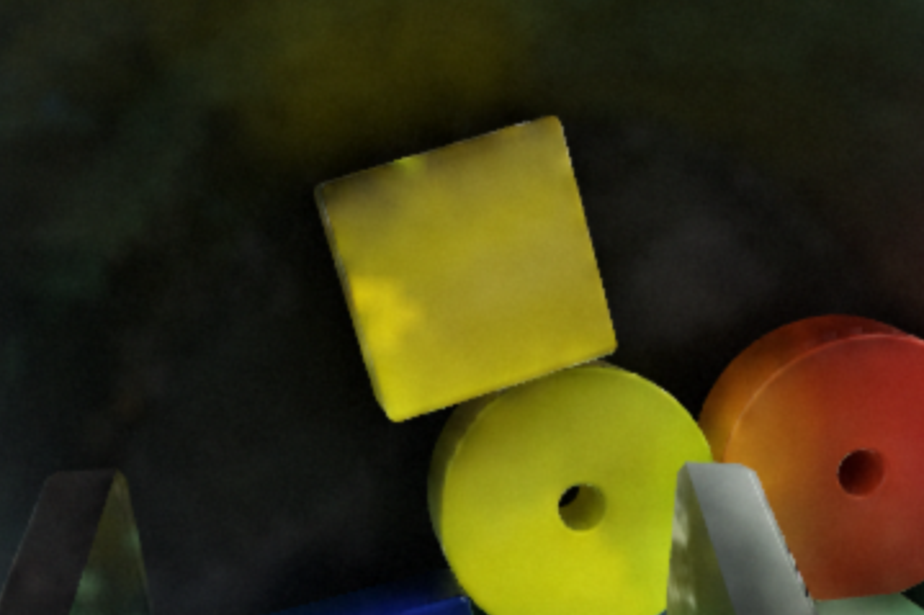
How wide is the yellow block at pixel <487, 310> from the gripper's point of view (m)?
Roughly 0.031 m.
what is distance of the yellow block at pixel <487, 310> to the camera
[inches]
Roughly 5.5 in.
